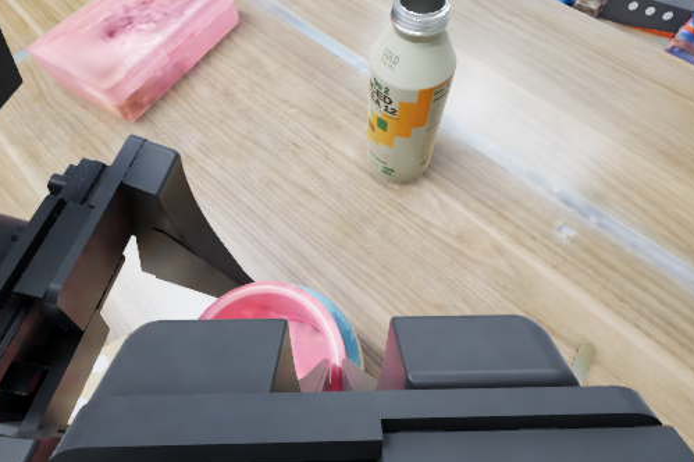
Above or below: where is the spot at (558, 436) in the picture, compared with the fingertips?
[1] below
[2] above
[1] below
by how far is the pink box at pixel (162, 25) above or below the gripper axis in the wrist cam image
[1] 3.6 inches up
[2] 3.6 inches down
[1] 3.6 inches up
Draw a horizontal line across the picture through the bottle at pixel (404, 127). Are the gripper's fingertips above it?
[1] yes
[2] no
[2] no
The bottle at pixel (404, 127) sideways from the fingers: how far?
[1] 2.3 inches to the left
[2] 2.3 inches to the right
[2] 2.3 inches to the right
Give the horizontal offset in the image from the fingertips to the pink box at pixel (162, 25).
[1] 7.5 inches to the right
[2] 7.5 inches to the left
[2] 7.5 inches to the left
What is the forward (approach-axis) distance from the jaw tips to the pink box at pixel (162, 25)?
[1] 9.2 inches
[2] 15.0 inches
[2] 15.0 inches
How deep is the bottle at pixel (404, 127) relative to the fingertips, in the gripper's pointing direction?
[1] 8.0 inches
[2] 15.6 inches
[1] 8.0 inches
